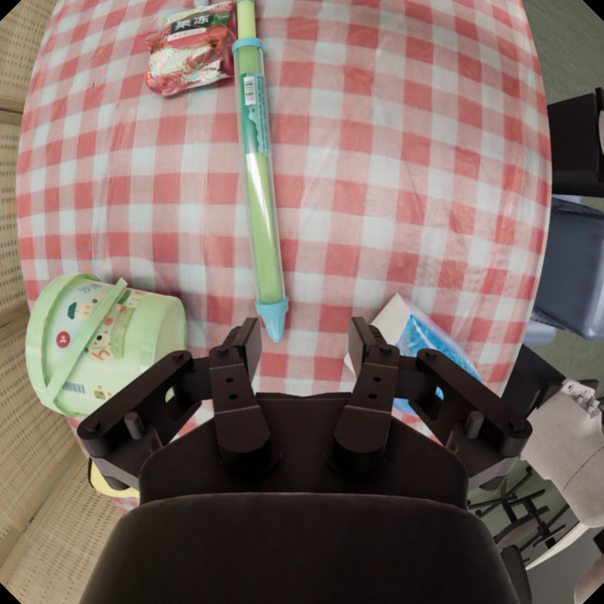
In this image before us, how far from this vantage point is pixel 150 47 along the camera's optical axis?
0.561 feet

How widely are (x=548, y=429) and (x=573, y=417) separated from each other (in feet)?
0.15

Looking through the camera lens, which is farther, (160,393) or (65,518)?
(65,518)

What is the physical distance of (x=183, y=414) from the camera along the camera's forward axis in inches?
3.94

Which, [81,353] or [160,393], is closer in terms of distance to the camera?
[160,393]

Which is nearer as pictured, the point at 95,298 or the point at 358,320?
the point at 358,320

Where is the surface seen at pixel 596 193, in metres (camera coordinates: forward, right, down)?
(0.296, 0.550, -0.203)

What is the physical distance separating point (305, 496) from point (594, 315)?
51.8 centimetres

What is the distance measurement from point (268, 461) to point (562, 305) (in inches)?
21.24

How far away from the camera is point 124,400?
0.08 m

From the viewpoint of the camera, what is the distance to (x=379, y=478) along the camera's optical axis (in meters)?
0.05

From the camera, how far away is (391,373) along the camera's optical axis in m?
0.09

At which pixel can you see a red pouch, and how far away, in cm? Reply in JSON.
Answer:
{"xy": [179, 60], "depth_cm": 17.5}

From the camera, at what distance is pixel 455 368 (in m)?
0.09

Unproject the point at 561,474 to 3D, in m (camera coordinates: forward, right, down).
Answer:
(0.241, 0.390, 0.260)

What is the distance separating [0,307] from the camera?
38.5 centimetres

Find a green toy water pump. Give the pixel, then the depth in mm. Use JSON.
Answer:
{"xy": [249, 47], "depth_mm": 179}

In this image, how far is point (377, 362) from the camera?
4.01 inches

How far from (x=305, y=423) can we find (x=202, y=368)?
2.11 inches
